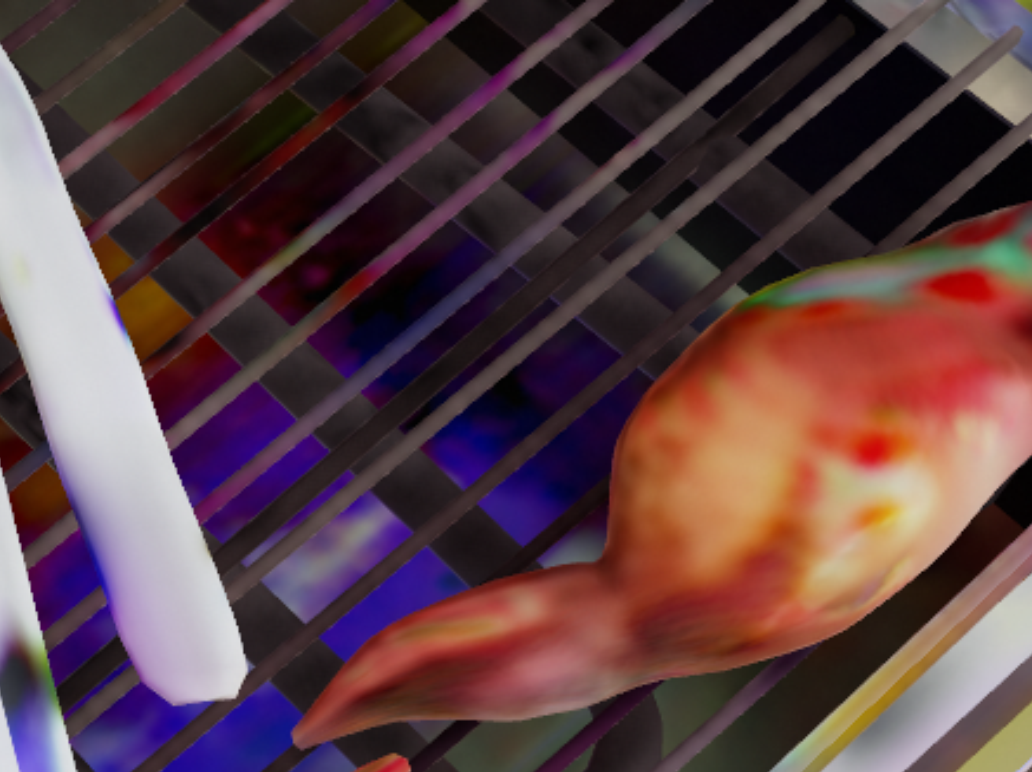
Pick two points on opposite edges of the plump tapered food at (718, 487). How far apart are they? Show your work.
Actual size ≈ 5.2 cm
Opposite edges: (639, 401), (847, 627)
Apparent size = √((847 - 639)² + (627 - 401)²) = 307 px
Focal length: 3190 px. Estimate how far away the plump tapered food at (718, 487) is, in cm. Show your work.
Depth = focal length × actual size / apparent size = 3190 × 5.2 / 307 = 54.0 cm
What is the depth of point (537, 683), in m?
0.538
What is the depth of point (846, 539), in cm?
52.3
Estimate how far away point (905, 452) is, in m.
0.522
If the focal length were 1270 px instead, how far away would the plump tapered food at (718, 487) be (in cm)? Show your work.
Depth = focal length × actual size / apparent size = 1270 × 5.2 / 307 = 21.5 cm
